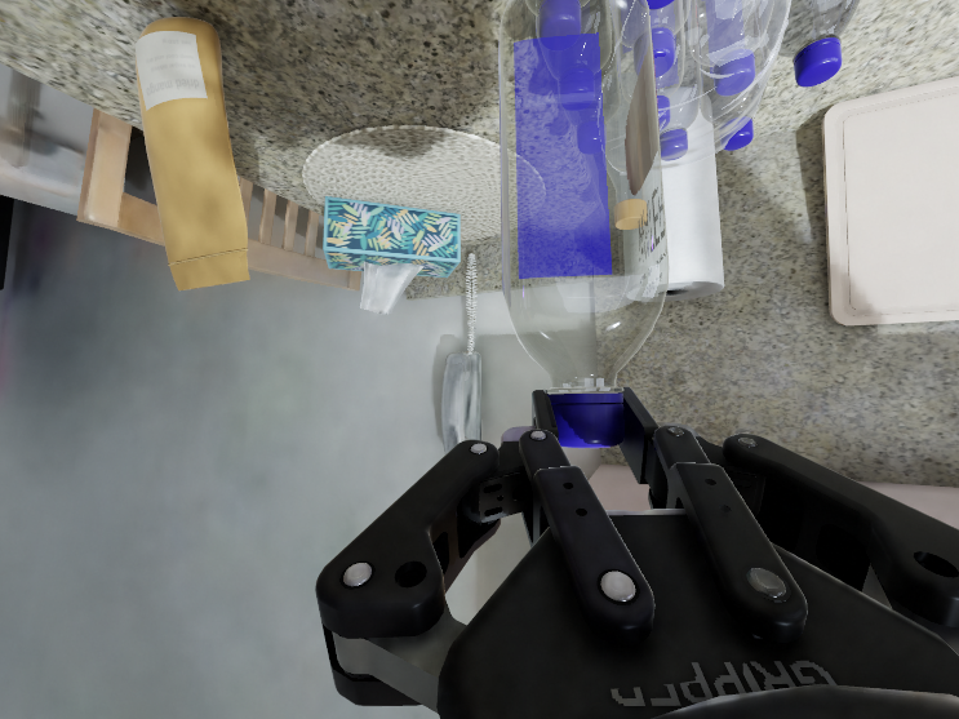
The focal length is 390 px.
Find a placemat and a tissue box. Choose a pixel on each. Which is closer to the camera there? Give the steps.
Placemat: at (365, 163), depth ≈ 55.5 cm
Tissue box: at (368, 242), depth ≈ 66.5 cm
Depths: 55.5 < 66.5
Closer: placemat
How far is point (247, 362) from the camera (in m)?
1.20
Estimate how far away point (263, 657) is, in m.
1.06
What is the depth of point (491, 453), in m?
0.11
